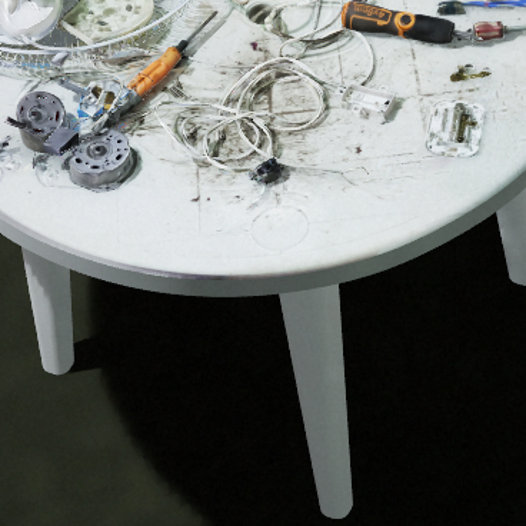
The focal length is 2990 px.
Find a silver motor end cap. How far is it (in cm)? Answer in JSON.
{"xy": [96, 157], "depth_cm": 436.3}
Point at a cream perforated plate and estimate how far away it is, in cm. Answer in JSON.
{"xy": [77, 16], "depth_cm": 453.6}
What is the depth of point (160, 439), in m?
5.01
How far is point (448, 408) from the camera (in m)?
5.05
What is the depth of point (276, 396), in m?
5.07
